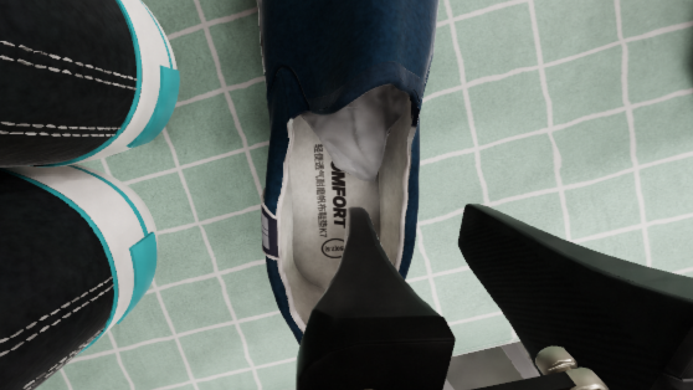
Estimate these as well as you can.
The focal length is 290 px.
gripper advance to level with the spot at pixel x=379, y=169 ... 46 millimetres
lateral gap from the fingertips to the spot at pixel x=384, y=134 ... left: 5 millimetres
Aim at the spot at pixel x=384, y=134 image vertical direction ... up
offset from gripper axis to the spot at pixel x=379, y=169 ... left: 2 millimetres, up: 5 millimetres
